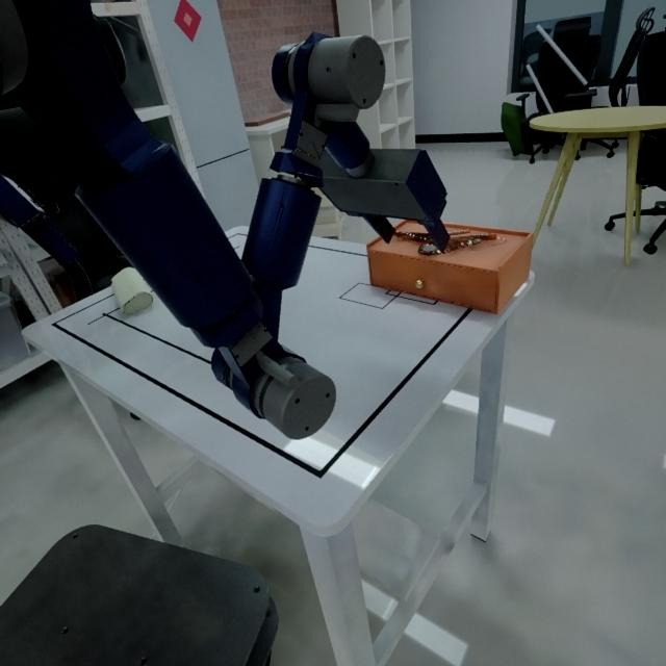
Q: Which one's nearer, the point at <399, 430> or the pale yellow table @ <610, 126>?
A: The point at <399, 430>
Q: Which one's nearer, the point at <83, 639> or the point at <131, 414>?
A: The point at <83, 639>
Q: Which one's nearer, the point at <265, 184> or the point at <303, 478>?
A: The point at <265, 184>
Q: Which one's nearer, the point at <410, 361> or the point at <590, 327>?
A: The point at <410, 361>
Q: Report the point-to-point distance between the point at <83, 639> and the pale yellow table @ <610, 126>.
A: 2558 mm
